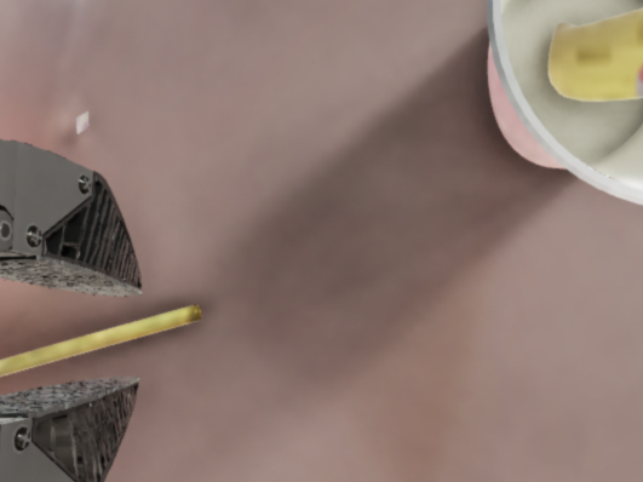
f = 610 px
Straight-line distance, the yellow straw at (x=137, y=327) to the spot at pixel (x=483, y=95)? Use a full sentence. A string stretched from the yellow straw at (x=137, y=327) to the spot at pixel (x=483, y=95) would measure 143 mm.
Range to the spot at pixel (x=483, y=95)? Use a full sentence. The distance from the camera to the spot at pixel (x=483, y=95) is 192 mm.
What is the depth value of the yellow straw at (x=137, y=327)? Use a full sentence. The camera is separated from the yellow straw at (x=137, y=327) by 218 mm.
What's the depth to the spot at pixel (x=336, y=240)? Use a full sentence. Seen from the camera, the spot at pixel (x=336, y=240) lies at a depth of 208 mm.
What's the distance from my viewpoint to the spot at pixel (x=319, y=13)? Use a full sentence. The spot at pixel (x=319, y=13) has a depth from the camera of 199 mm.
